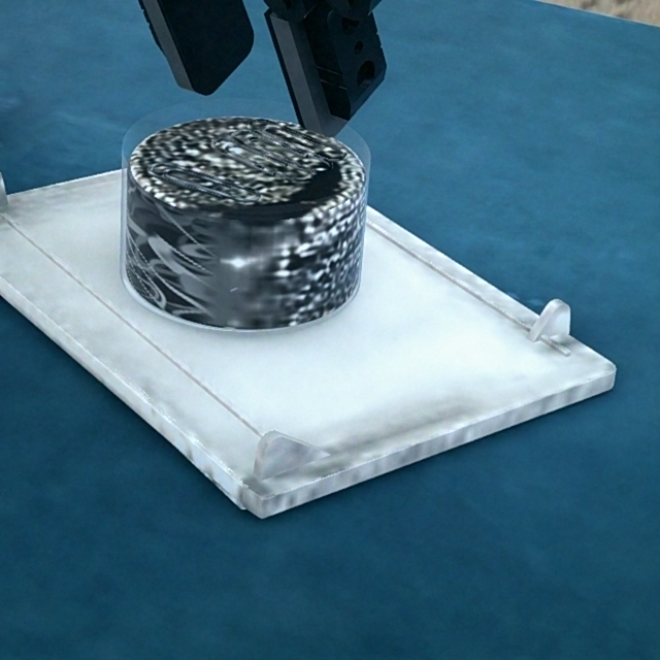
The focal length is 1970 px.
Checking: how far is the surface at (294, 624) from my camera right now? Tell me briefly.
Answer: That's 37.4 centimeters.
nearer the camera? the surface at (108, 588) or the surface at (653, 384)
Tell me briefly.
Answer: Going with the surface at (108, 588).
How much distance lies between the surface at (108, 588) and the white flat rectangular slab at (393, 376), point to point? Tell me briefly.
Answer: Around 9.3 centimeters, point to point.
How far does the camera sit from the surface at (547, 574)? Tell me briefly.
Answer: That's 39.2 centimeters.
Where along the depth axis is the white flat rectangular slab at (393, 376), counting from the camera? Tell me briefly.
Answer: Approximately 44.1 centimeters.
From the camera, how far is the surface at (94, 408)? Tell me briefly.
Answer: Estimated at 43.3 centimeters.
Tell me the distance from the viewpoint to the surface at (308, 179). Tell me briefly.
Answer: Roughly 45.5 centimeters from the viewpoint.
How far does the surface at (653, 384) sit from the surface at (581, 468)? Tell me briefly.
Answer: It comes to 4.2 centimeters.
